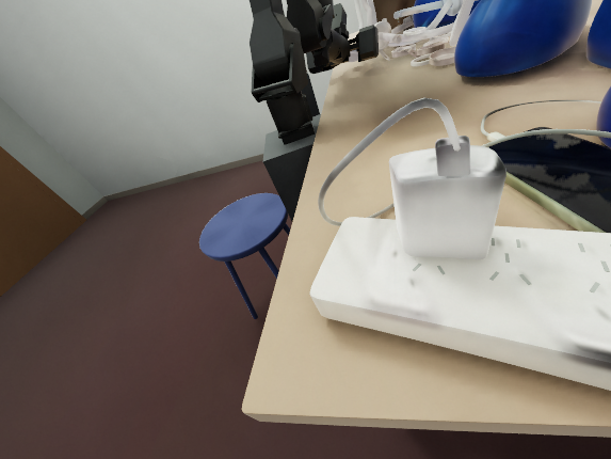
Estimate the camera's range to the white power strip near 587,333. 4.1 inches.
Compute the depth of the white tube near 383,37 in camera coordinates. 27.3 inches.
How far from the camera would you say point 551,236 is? 5.6 inches.
